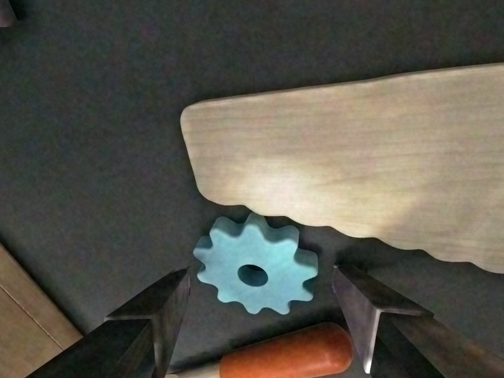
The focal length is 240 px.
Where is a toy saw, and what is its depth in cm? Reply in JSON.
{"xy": [472, 155], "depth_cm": 6.4}
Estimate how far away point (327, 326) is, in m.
0.111
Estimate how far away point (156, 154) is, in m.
0.093
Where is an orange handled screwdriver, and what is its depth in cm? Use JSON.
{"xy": [275, 363], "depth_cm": 11.7}
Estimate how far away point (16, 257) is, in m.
0.152
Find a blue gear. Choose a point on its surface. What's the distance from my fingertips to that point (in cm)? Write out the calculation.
Where the fingertips would meet: pixel (261, 270), depth ≈ 9.7 cm
Blue gear: pixel (267, 287), depth ≈ 10.2 cm
Forward = object depth − fingertip depth = 10.2 − 9.7 = 0.5 cm
Right of the fingertips ≈ 0.2 cm
Down from the fingertips ≈ 0.9 cm
Distance = √(forward² + right² + down²) = √(0.5² + 0.2² + 0.9²) = 1.0 cm
